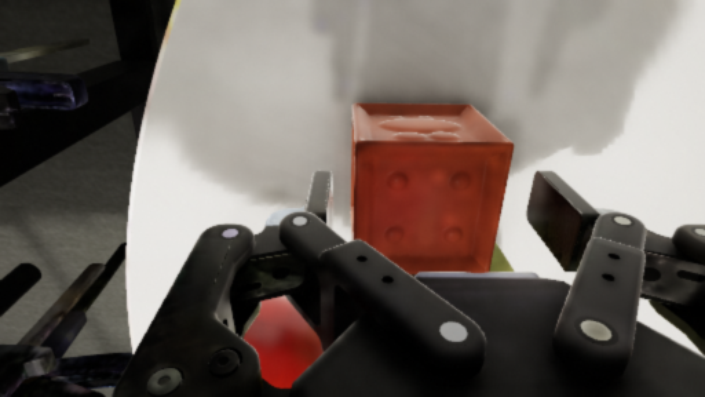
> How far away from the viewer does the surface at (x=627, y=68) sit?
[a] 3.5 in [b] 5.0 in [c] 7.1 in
[c]
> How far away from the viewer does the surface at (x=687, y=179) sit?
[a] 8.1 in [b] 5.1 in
[a]
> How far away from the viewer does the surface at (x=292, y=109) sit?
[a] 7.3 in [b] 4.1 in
[a]
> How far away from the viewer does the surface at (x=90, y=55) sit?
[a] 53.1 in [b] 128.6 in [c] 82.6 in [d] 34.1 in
[d]
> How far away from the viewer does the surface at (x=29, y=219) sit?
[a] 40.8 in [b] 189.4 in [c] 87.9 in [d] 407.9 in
[a]
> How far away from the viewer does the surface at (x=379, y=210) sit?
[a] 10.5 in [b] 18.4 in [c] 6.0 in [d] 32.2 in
[c]
